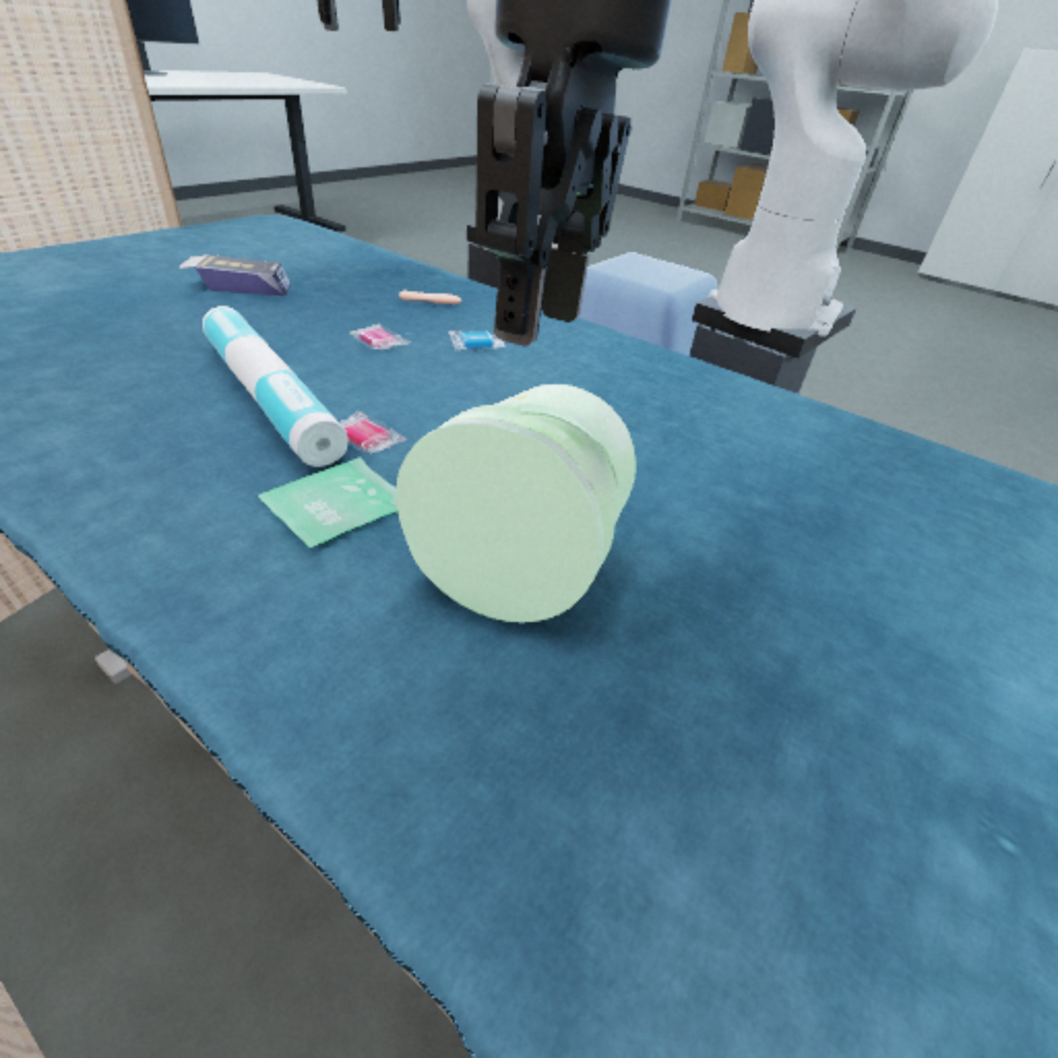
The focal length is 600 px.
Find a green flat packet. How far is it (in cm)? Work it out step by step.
Position in the image: (331, 507)
Edge pixels: (285, 520), (383, 481)
Size in pixels = sqrt((383 - 285)**2 + (520 - 481)**2) = 105 px
Real size ~ 9.0 cm
Depth = focal length * real size / size in pixels = 600 * 9.0 / 105 = 51.4 cm
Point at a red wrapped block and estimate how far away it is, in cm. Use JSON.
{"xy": [368, 439], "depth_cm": 56.4}
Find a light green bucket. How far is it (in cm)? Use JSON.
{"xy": [581, 414], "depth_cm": 40.4}
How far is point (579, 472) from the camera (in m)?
0.341
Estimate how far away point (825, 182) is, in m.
0.737
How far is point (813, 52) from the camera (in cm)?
68.1
